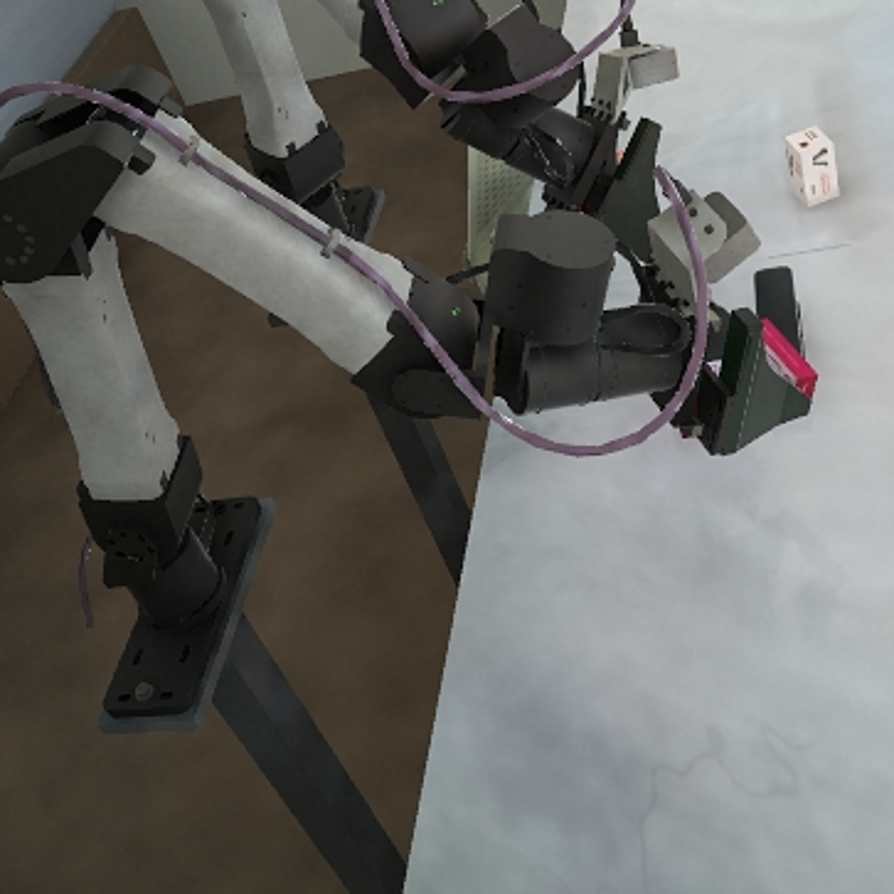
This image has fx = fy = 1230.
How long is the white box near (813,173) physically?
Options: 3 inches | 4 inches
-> 3 inches
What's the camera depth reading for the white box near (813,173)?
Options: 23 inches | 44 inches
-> 44 inches
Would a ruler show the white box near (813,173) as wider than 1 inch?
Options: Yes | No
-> Yes
